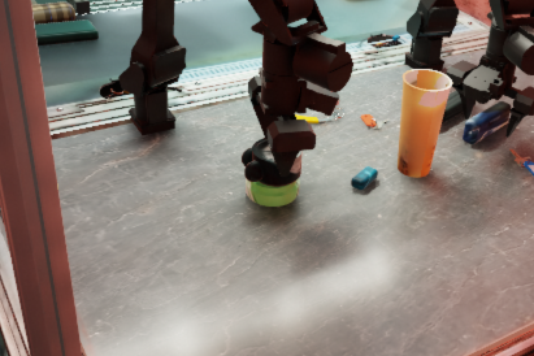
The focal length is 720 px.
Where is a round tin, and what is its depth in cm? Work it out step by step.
Pixel: (259, 194)
Edge pixels: (245, 192), (298, 193)
Size in pixels = sqrt((298 - 245)^2 + (193 - 192)^2) = 53 px
Real size ≈ 8.1 cm
Distance = focal length * real size / size in pixels = 720 * 8.1 / 53 = 110.0 cm
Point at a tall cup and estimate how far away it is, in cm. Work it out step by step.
Pixel: (419, 131)
Edge pixels: (421, 176), (428, 69)
Size in pixels = sqrt((428 - 421)^2 + (176 - 69)^2) = 107 px
Real size ≈ 17.9 cm
Distance = focal length * real size / size in pixels = 720 * 17.9 / 107 = 120.4 cm
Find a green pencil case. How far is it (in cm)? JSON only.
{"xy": [51, 30], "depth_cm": 149.9}
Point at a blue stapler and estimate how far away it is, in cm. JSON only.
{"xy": [472, 134], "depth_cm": 129.1}
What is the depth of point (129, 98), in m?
1.349
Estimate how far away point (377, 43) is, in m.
1.667
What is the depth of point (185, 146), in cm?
121.8
